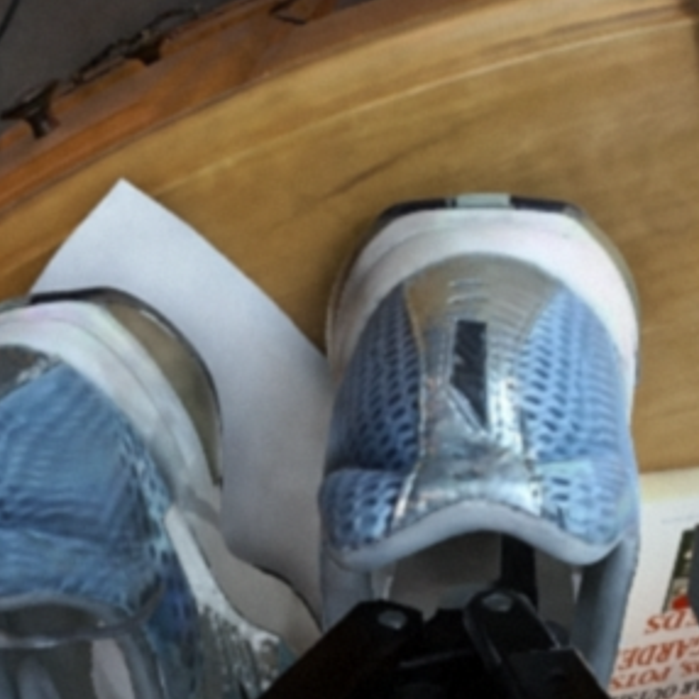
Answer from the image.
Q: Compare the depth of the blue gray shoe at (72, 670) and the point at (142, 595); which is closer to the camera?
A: the point at (142, 595)
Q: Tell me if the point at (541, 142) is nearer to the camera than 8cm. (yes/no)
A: no
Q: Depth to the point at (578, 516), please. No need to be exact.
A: 11cm
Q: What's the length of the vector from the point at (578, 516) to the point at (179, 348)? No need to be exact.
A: 13cm
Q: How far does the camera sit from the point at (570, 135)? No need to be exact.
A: 18cm
